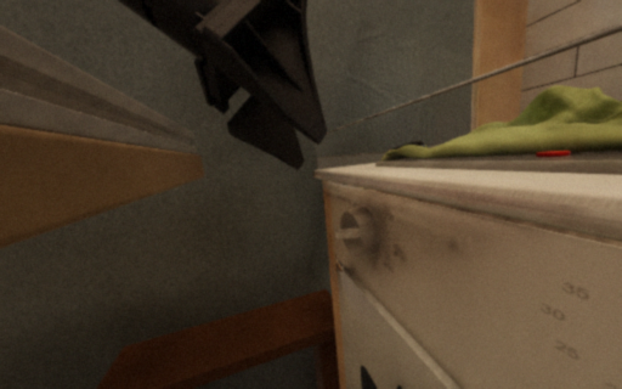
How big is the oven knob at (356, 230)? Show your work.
True size ≈ 3.4 cm
Opposite edges: (349, 209), (365, 256)
Apparent size = √((365 - 349)² + (256 - 209)²) = 50 px
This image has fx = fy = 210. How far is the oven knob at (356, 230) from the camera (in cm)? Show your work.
Depth = focal length × true size / apparent size = 210 × 3.4 / 50 = 14.3 cm
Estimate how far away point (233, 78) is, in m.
0.127
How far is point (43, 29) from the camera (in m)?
0.227
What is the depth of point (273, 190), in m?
0.327
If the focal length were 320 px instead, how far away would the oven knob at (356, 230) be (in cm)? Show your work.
Depth = focal length × true size / apparent size = 320 × 3.4 / 50 = 21.8 cm
